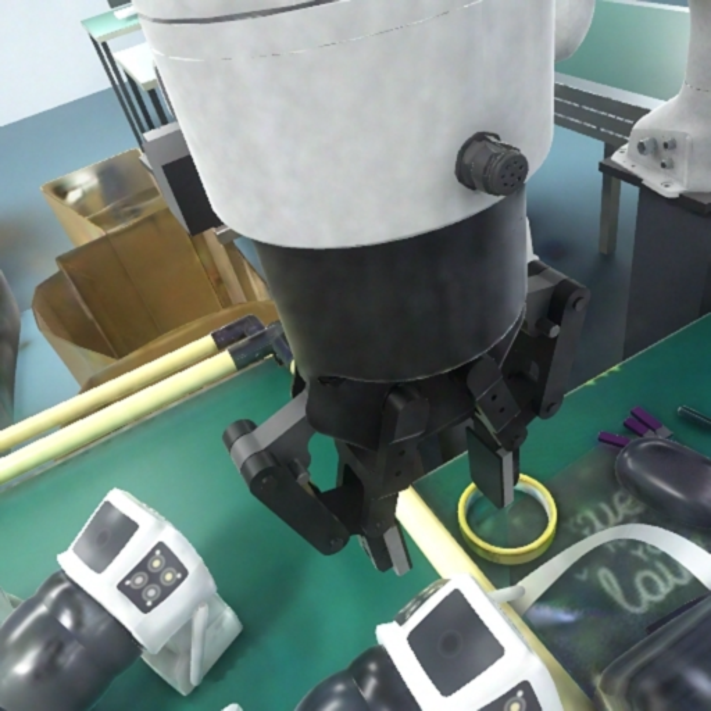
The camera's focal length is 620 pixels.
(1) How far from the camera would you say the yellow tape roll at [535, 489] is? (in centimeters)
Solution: 58.2 cm
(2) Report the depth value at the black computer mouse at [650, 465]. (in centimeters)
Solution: 54.8 cm
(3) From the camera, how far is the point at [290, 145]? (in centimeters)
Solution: 11.6 cm
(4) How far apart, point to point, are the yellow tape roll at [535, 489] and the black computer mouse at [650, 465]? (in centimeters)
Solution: 10.2 cm
